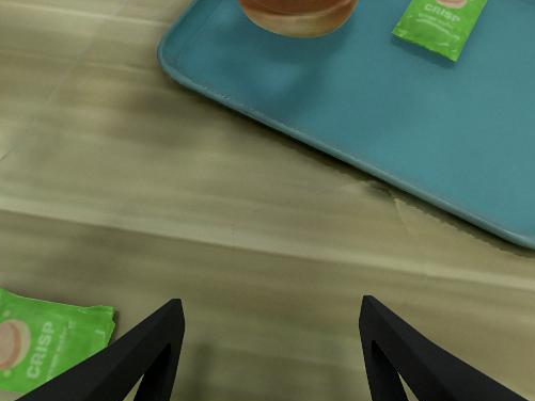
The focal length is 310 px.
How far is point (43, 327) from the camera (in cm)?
16.4
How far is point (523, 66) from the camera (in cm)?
23.6
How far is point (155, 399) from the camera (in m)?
0.09
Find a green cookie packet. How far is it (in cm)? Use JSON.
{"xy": [441, 12], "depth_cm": 22.9}
